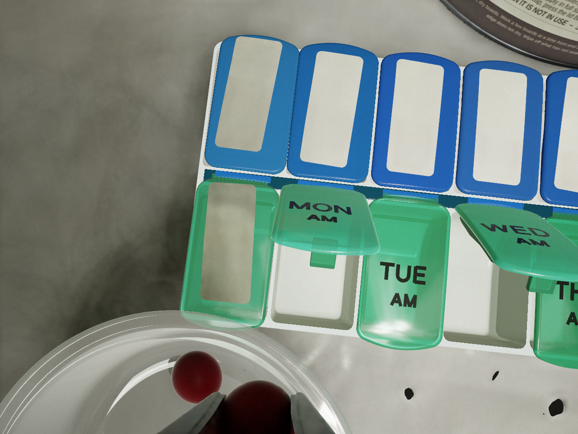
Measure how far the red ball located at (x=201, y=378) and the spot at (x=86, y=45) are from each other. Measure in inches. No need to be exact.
5 inches
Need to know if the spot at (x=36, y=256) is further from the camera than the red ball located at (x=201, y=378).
yes
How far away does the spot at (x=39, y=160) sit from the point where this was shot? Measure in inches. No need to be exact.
7 inches
